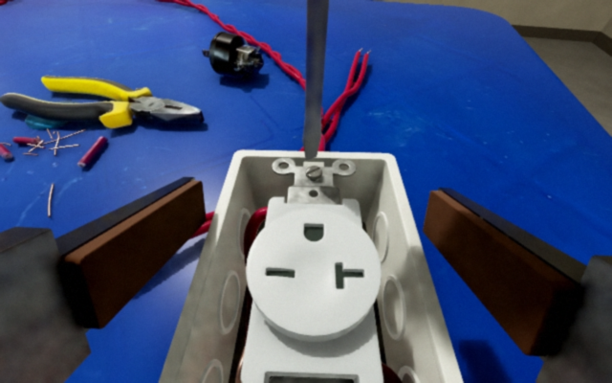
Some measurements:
In the wrist camera image, does the gripper need to move up or down to point straight at the red twisted wires @ (338, 106)?
Answer: up
In the wrist camera image, does the gripper need to move up or down to point straight at the black plug @ (237, 62)?
Answer: up
In the wrist camera image, does the gripper need to move up or down to point straight at the point at (169, 295)?
Answer: down
